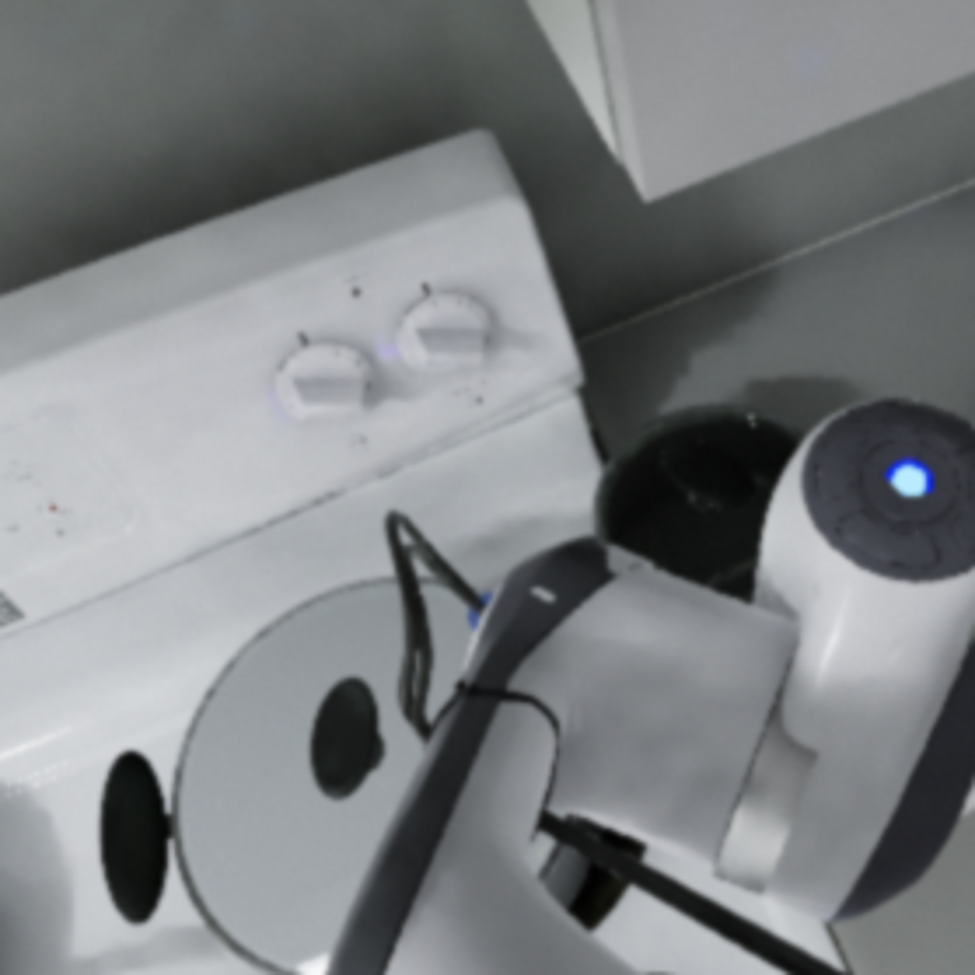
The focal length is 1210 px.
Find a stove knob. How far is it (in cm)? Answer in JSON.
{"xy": [309, 382], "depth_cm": 65.9}
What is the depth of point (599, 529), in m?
0.761
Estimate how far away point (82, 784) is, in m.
0.819
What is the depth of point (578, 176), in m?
0.792
